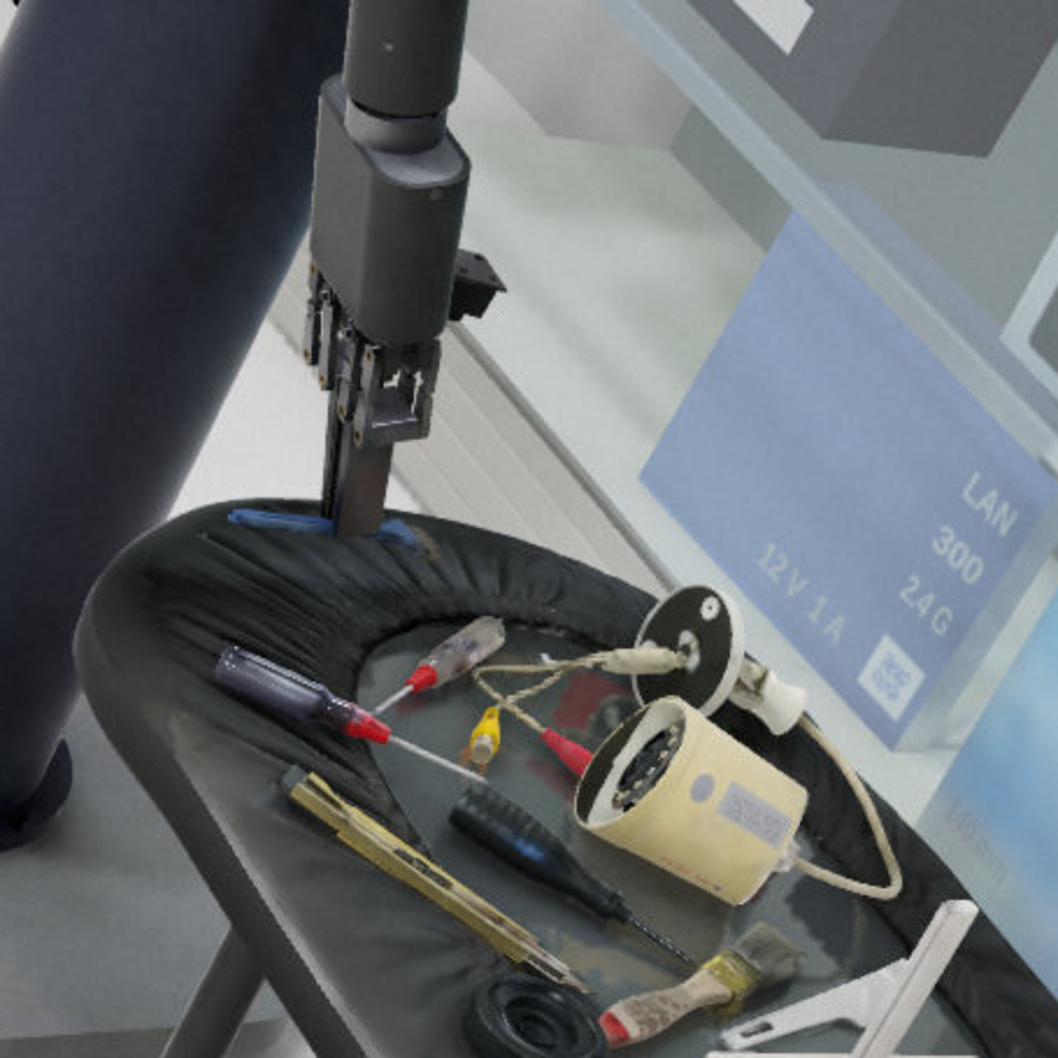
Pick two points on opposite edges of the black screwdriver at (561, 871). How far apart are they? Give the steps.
Real size ≈ 12.2 cm
Edge pixels: (459, 799), (697, 966)
Size in the image = √((697 − 459)² + (966 − 799)²) = 291 px
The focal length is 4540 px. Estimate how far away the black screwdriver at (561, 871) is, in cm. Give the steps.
Distance from the camera = focal length × real size / size in the image = 4540 × 12.2 / 291 = 190.3 cm
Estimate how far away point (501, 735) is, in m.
2.01
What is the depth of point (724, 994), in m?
1.89
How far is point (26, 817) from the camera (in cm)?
243.8
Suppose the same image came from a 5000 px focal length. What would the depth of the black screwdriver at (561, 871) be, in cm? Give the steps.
Distance from the camera = focal length × real size / size in the image = 5000 × 12.2 / 291 = 209.6 cm
